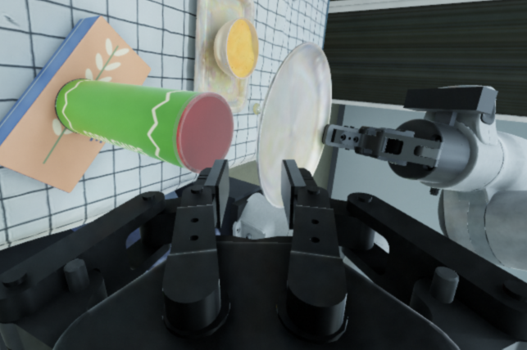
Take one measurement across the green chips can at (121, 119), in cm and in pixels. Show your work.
Physical size ≈ 6.0 cm
Edge pixels: (116, 145), (130, 84)
Apparent size = √((130 − 116)² + (145 − 84)²) = 63 px
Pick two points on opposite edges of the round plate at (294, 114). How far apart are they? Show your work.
Physical size ≈ 13.6 cm
Edge pixels: (274, 206), (312, 42)
Apparent size = √((312 − 274)² + (206 − 42)²) = 168 px
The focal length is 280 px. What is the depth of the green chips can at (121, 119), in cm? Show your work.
Distance = focal length × physical size ÷ apparent size = 280 × 6.0 ÷ 63 = 26.7 cm
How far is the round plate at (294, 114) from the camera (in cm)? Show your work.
Distance = focal length × physical size ÷ apparent size = 280 × 13.6 ÷ 168 = 22.7 cm
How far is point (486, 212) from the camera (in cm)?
34.0
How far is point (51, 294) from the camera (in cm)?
7.3
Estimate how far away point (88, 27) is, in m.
0.325
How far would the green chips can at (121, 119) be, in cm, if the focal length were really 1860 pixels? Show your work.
Distance = focal length × physical size ÷ apparent size = 1860 × 6.0 ÷ 63 = 177.1 cm
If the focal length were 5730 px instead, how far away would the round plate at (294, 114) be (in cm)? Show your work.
Distance = focal length × physical size ÷ apparent size = 5730 × 13.6 ÷ 168 = 463.9 cm
